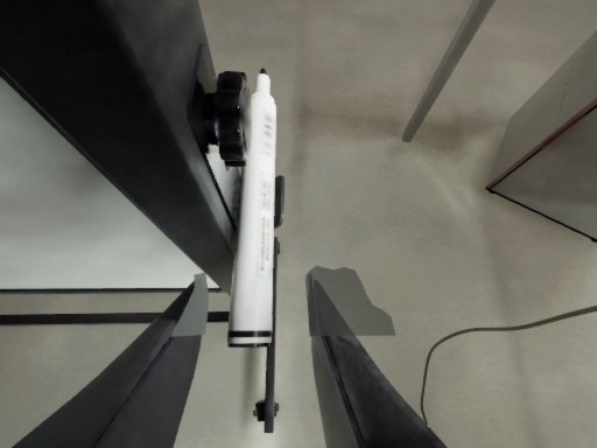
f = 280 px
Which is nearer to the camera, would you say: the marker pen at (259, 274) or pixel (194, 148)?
pixel (194, 148)

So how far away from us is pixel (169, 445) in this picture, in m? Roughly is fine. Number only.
0.08

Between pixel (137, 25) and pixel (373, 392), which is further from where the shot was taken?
pixel (373, 392)

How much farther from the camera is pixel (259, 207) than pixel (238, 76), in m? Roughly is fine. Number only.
0.05

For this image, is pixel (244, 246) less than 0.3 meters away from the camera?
yes

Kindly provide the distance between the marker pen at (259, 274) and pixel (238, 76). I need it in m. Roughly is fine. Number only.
0.06

